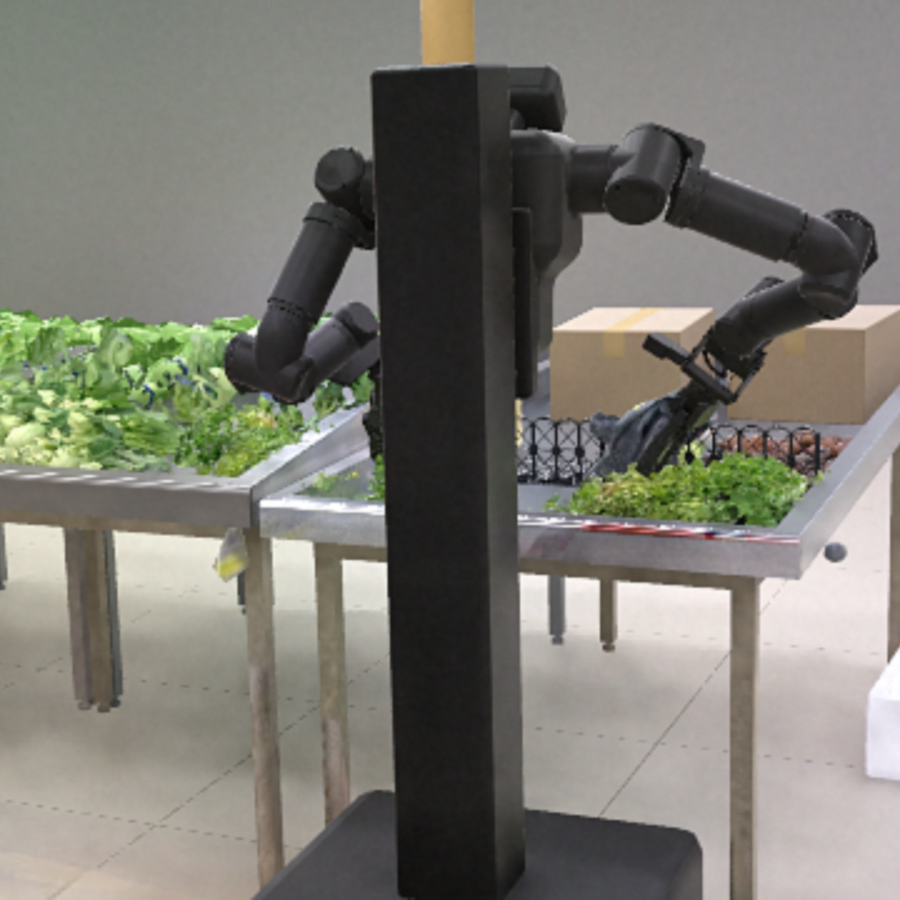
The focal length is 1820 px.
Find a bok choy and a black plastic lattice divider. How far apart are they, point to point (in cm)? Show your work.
Bok choy: at (96, 426), depth ≈ 339.8 cm
Black plastic lattice divider: at (523, 476), depth ≈ 334.8 cm
Gap in the image plane ≈ 79.6 cm
Depth gap = 339.8 − 334.8 = 5.0 cm
Straight-line distance = √(gap in the image plane² + depth gap²) = √(79.6² + 5.0²) = 79.8 cm
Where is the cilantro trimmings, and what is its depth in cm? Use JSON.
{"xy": [646, 508], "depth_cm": 282.6}
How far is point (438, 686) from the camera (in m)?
2.543
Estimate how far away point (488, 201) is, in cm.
242.9
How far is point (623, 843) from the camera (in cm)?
278.2
